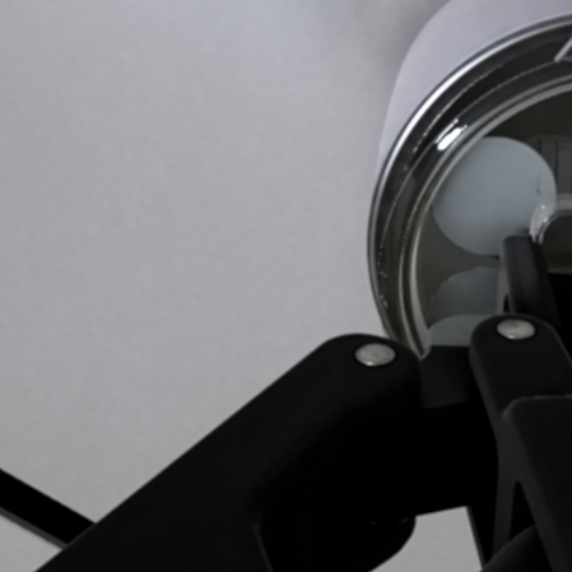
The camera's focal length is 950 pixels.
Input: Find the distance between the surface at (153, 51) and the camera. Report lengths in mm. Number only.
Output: 260
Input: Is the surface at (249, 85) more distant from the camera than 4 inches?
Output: yes
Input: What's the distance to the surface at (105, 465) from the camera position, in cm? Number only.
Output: 32.0
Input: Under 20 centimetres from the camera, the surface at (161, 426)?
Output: no
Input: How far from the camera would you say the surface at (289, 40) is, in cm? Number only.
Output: 25.3
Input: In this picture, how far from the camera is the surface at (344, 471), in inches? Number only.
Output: 4.8
